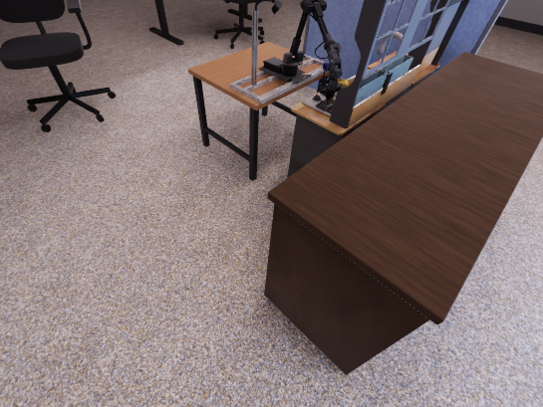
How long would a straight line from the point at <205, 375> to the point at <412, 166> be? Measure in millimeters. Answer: 1025
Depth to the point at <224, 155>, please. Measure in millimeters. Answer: 1861
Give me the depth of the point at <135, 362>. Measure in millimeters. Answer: 1015
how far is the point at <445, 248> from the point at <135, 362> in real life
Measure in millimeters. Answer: 1118
